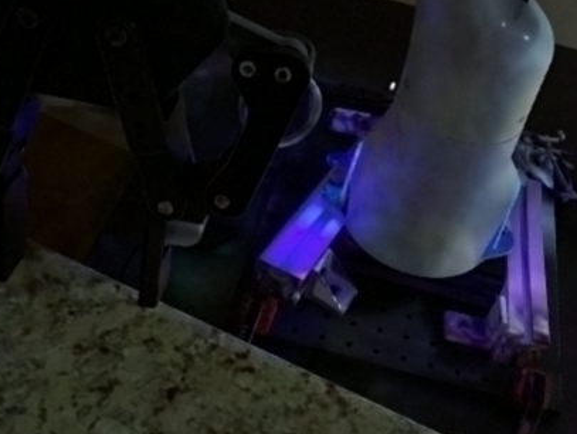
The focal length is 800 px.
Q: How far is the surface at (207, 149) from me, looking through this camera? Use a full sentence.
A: Measured from the camera, the surface at (207, 149) is 892 mm away.
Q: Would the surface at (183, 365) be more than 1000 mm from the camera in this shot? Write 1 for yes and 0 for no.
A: 0
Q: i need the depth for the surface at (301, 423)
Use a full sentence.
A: The z-distance from the camera to the surface at (301, 423) is 518 mm.
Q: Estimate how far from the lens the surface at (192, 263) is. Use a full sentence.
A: The surface at (192, 263) has a depth from the camera of 765 mm.
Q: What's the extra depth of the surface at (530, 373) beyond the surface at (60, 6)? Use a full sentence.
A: Depth-wise, the surface at (530, 373) exceeds the surface at (60, 6) by 462 mm.
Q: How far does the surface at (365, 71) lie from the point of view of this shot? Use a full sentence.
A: The camera depth at the surface at (365, 71) is 1060 mm.
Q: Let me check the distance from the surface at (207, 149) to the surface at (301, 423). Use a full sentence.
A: The surface at (207, 149) and the surface at (301, 423) are 439 mm apart.
